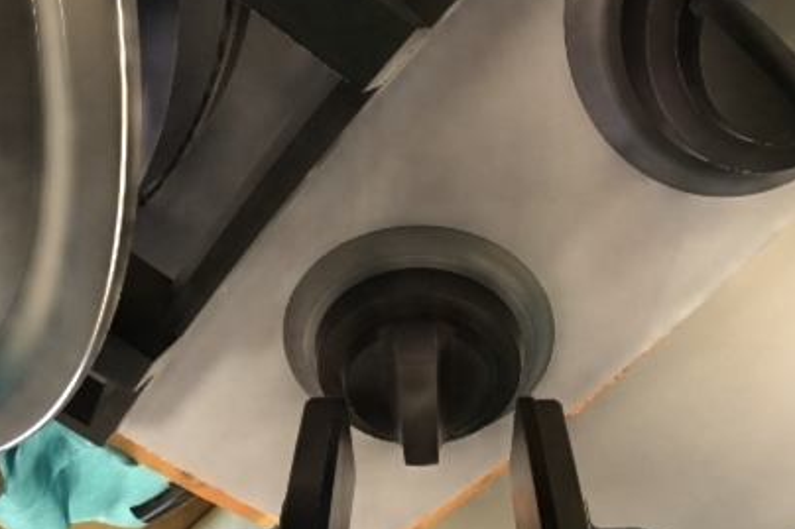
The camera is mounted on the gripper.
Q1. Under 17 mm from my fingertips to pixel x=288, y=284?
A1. No

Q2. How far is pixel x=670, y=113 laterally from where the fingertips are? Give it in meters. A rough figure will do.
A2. right 0.03

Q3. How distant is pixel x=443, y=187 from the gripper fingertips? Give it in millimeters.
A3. 43

